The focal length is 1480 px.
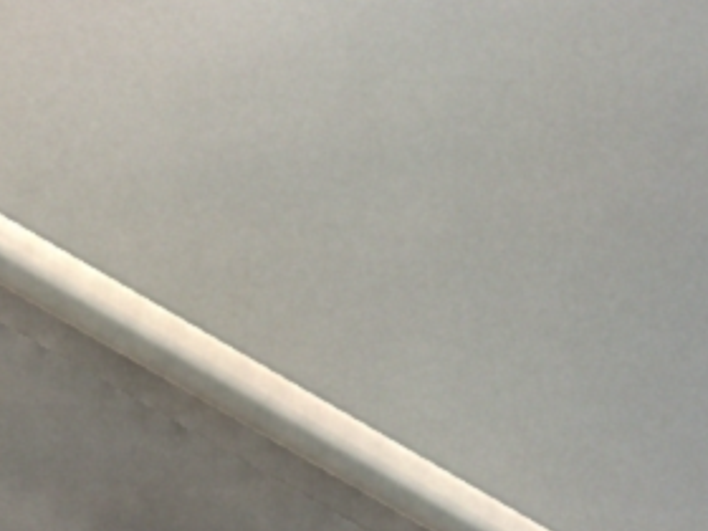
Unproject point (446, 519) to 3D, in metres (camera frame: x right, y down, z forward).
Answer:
(0.015, 0.043, 0.253)

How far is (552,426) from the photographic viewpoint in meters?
0.256

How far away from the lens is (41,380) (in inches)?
12.18

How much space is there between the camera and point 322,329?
0.819ft

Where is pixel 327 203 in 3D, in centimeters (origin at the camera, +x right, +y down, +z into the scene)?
(-0.4, -1.0, 24.6)

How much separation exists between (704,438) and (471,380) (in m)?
0.041

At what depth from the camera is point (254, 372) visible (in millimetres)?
248

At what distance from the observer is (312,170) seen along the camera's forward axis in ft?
0.804

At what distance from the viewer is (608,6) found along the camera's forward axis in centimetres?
24.5

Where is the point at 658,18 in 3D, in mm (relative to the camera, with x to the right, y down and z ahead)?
(50, -40, 246)

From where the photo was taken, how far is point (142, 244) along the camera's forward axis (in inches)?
9.63

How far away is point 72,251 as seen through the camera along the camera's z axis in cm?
24.4

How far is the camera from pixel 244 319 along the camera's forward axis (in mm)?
248
